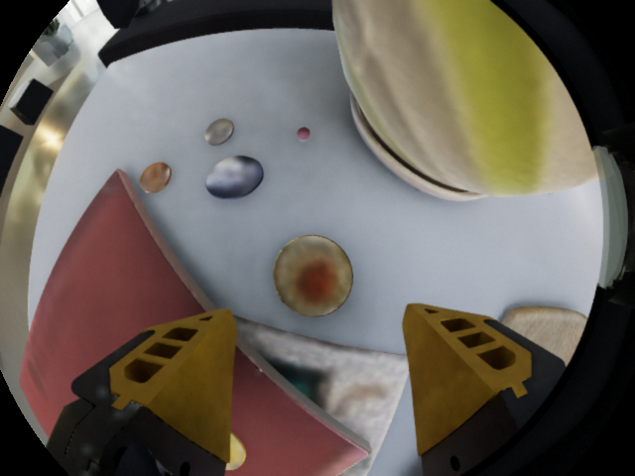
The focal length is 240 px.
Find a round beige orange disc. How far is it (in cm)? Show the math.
Pixel: (302, 272)
Opposite edges: (313, 235), (313, 317)
Size in pixels = 317 - 235 = 82 px
Physical size: about 4.6 cm
Depth = focal length * physical size / size in pixels = 240 * 4.6 / 82 = 13.5 cm
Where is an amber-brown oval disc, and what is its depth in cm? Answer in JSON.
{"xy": [153, 181], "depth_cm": 13.9}
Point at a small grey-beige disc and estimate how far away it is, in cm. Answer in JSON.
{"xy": [226, 128], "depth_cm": 14.7}
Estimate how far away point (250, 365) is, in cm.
10.8
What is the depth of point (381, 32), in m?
0.05
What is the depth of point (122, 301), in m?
0.11
